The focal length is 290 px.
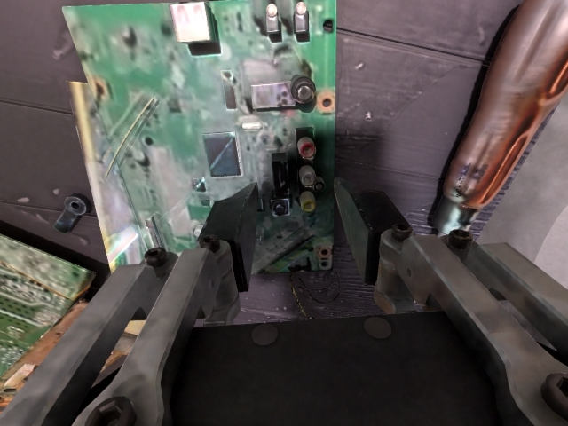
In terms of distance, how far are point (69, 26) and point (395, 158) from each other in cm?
16.8

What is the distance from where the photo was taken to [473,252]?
6.1 cm

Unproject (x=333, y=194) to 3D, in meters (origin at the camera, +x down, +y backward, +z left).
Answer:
(-0.011, -0.168, -0.029)

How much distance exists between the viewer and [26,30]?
13.3cm

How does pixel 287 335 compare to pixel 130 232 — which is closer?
pixel 287 335

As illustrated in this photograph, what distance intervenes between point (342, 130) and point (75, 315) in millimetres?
208

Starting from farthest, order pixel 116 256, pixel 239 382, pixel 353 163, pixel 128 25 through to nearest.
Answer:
pixel 116 256, pixel 353 163, pixel 128 25, pixel 239 382

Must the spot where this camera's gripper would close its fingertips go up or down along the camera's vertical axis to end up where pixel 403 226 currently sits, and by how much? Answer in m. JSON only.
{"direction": "down", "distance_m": 0.017}

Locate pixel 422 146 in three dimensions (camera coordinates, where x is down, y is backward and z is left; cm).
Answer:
(-3.7, -15.9, -7.6)

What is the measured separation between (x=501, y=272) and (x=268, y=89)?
114mm

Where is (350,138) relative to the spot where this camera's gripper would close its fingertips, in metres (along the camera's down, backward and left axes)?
(-0.028, -0.017, -0.030)

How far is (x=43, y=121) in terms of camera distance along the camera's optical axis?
152mm

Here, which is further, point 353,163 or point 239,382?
point 353,163

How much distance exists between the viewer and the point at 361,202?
0.097 meters

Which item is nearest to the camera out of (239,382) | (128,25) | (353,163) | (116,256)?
(239,382)

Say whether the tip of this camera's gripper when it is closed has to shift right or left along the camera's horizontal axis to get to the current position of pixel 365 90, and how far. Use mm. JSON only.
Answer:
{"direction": "right", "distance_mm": 35}

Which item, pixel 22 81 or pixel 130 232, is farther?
pixel 130 232

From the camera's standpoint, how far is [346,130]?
154 mm

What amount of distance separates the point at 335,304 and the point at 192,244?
0.372 feet

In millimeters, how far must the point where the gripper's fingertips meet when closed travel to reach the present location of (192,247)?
85

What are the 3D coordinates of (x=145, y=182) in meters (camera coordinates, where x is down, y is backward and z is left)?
(-0.017, -0.161, 0.078)

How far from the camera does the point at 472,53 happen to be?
0.138 meters

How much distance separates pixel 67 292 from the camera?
0.188 meters

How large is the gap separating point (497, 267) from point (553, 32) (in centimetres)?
11.2

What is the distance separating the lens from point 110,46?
0.130 metres

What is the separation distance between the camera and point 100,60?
5.22 inches

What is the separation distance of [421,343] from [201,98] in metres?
0.137
